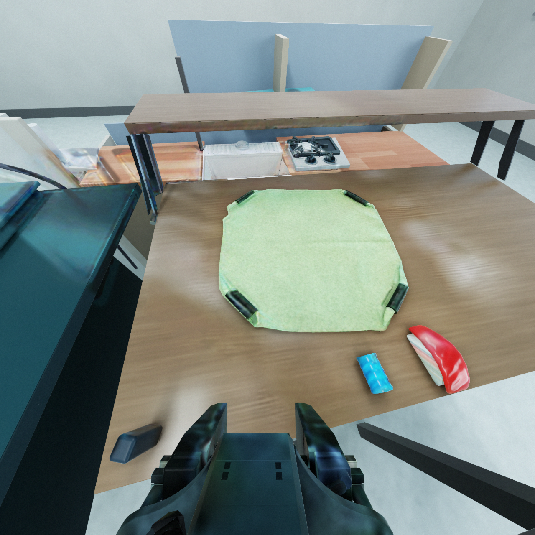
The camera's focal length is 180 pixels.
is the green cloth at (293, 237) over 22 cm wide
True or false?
true
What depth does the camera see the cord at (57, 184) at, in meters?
0.366 m
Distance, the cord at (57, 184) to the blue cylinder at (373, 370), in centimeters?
64.5 cm
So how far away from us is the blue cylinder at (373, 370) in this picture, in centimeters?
18.9 cm
